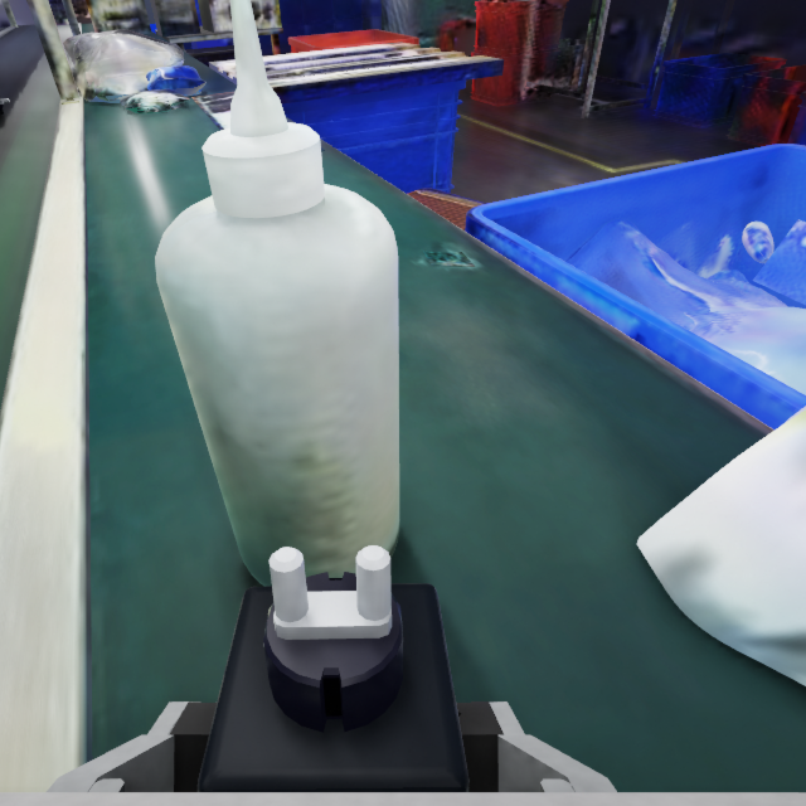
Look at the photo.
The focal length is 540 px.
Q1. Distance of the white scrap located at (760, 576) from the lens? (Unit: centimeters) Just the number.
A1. 19.3

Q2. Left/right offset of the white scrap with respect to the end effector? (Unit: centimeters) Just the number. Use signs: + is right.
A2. 14.8

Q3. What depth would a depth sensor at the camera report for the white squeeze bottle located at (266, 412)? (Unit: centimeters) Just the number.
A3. 16.3

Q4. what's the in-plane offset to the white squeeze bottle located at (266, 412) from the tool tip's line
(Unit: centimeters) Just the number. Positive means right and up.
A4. -2.3, 8.2

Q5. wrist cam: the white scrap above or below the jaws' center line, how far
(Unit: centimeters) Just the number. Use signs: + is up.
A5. 2.4

